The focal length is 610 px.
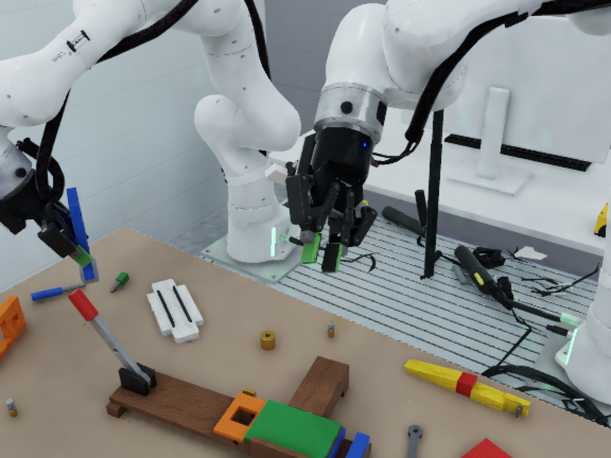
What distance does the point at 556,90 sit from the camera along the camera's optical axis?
151.4 cm

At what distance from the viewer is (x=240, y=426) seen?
2.760 feet

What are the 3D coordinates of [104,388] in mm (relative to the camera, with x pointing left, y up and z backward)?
(322, -256, -963)

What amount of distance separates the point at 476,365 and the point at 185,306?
570 millimetres

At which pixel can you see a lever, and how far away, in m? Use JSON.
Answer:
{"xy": [77, 295], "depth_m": 0.876}

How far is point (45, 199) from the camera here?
93.1 cm

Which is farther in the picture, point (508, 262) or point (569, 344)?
point (508, 262)

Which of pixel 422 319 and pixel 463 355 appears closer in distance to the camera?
pixel 463 355

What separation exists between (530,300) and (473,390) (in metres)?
0.508

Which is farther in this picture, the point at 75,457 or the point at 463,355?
the point at 463,355

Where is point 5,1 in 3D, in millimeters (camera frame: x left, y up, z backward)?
(1047, 796, -2083)

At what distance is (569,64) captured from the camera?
1.472 metres

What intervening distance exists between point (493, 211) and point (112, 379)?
1.019 m

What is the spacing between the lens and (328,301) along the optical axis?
4.525ft

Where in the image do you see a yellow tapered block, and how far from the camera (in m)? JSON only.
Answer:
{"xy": [467, 386], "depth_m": 0.936}

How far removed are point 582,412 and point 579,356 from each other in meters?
0.103

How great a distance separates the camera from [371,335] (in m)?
1.071

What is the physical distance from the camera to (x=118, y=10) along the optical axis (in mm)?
929

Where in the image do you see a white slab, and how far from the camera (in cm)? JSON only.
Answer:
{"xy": [180, 323], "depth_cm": 108.4}

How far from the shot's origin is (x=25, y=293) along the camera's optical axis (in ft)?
3.907
